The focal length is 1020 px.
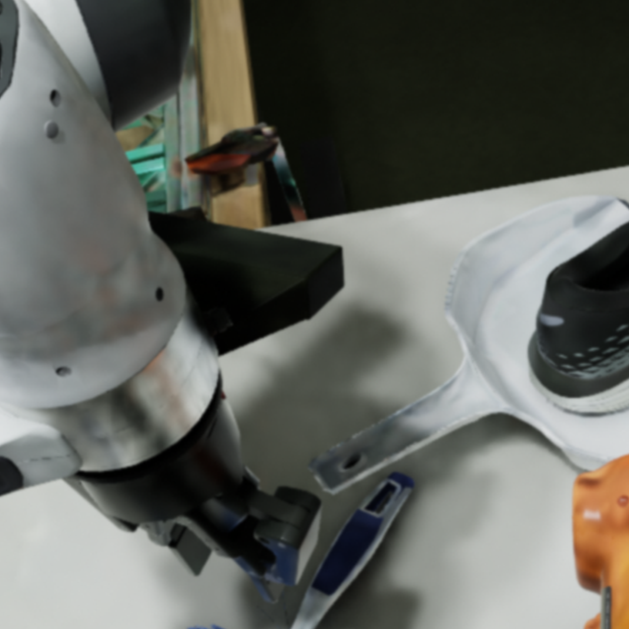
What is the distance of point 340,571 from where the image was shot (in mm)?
645

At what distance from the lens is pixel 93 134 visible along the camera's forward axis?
327 millimetres

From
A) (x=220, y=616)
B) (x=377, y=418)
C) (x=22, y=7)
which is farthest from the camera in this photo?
(x=377, y=418)

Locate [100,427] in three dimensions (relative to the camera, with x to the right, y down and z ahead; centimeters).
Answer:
(-7.9, 4.2, 38.2)

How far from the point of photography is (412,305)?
79.4 cm

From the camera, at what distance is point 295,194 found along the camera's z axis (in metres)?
1.141

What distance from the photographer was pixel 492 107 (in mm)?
2197

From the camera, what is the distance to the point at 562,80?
7.210ft

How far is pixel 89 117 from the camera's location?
1.070 feet

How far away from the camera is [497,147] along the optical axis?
2.119m

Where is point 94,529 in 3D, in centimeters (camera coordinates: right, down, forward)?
(-15.7, 15.5, 73.8)

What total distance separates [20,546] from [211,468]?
1.176 ft

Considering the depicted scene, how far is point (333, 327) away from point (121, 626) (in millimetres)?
271

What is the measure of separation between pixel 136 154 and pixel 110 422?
2.643 ft

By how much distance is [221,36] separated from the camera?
1.316 meters

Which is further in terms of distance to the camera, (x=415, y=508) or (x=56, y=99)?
(x=415, y=508)

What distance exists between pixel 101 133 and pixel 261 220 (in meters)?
0.767

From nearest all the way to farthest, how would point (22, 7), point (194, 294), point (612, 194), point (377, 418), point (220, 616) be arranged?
point (22, 7) < point (194, 294) < point (220, 616) < point (377, 418) < point (612, 194)

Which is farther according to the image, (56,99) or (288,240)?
(288,240)

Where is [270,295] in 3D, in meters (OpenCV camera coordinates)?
(-0.019, -0.008, 0.443)

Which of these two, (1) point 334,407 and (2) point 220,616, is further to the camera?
(1) point 334,407

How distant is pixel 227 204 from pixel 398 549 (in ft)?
1.819

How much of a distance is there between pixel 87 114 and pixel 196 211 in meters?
0.755
